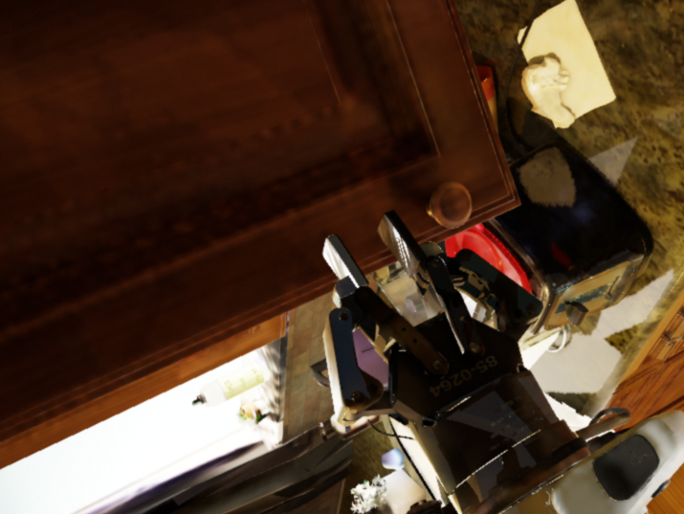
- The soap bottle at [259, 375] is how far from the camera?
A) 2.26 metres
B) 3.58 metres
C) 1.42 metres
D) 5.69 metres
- A
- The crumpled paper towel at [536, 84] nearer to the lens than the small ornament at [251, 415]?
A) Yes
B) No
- A
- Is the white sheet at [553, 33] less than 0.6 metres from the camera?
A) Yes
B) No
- B
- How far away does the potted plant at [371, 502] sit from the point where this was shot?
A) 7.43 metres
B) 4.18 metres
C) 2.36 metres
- C
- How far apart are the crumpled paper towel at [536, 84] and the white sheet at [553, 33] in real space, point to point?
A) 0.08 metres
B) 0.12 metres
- A
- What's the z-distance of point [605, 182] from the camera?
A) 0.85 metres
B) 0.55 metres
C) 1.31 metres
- C
